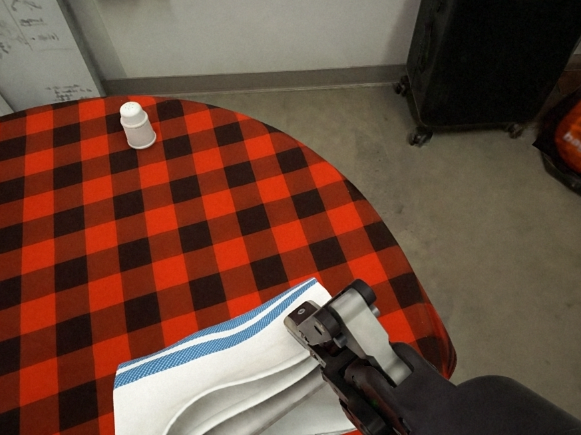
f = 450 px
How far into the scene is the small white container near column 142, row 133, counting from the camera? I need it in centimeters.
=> 67.1
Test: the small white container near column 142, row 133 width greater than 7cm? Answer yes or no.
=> No.
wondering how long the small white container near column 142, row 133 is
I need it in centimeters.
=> 7.7
